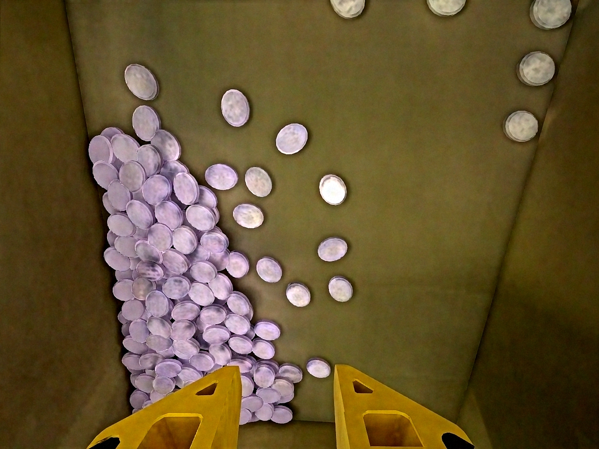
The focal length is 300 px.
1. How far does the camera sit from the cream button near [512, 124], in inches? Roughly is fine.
4 in
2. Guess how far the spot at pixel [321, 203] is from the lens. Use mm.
121 mm
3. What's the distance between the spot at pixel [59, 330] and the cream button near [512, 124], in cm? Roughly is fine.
18 cm
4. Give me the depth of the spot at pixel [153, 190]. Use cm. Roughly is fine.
11 cm
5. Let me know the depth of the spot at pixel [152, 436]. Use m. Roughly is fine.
0.07 m
